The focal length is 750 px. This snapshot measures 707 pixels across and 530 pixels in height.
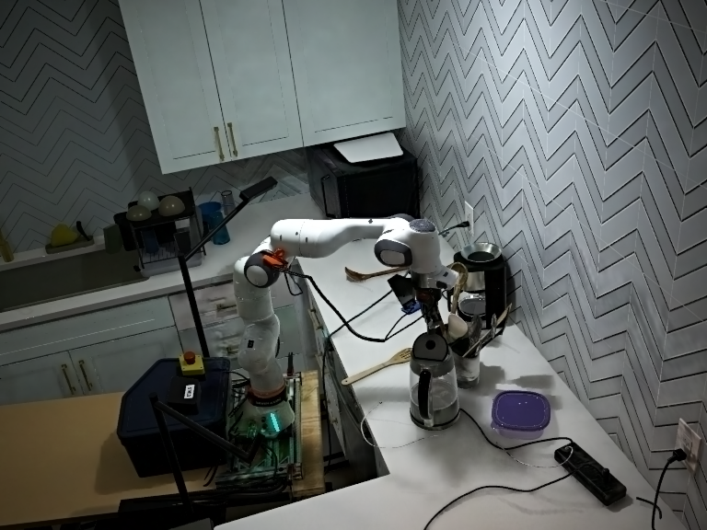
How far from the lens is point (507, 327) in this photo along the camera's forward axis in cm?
266.7

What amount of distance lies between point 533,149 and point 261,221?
1.687 metres

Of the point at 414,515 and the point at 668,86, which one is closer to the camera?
the point at 668,86

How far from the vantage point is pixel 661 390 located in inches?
72.52

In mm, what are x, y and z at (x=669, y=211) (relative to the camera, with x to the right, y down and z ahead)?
(694, -118, 1646)

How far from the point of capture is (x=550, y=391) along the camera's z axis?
7.725 feet

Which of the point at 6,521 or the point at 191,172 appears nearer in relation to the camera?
the point at 6,521

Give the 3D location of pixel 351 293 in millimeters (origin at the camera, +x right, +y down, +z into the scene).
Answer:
(-9, 114, 2961)

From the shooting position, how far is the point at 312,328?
3.491 meters

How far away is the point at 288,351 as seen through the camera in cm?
349.5

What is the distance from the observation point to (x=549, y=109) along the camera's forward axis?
2076 millimetres

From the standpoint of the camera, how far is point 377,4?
3.149 metres

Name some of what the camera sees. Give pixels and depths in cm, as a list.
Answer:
- white tray (375, 150): 327.2 cm
- purple-lidded container (515, 411): 221.8 cm
- glass electric kettle (426, 376): 214.2 cm

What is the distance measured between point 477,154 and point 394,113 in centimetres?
82.2

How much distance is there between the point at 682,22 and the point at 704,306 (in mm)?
590

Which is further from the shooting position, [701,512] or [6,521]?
[6,521]

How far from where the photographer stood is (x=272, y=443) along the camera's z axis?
2.523 m

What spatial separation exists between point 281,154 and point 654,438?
232.1 centimetres
